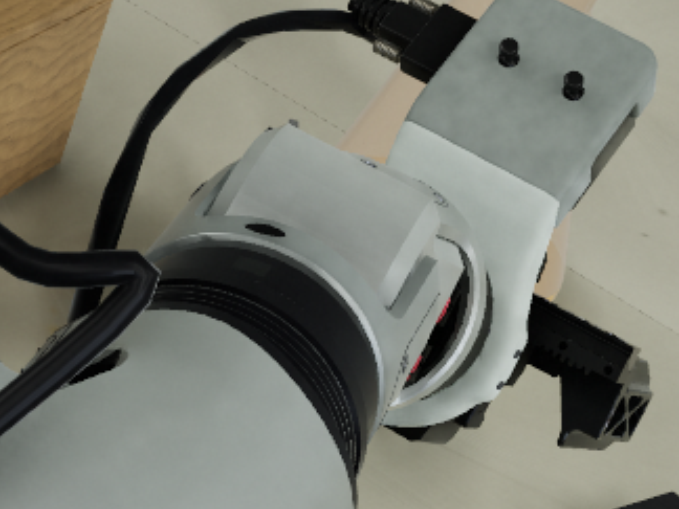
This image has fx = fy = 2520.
In the real scene, pixel (434, 371) and pixel (648, 26) are separated by 0.663 m, point to point.
The scene depth at pixel (581, 285) is 0.983 m.
The distance from the camera to pixel (564, 172) is 0.645 m.
Seen from the camera, pixel (648, 26) lies at a depth of 1.248 m.
The scene depth at pixel (434, 371) is 0.614 m.
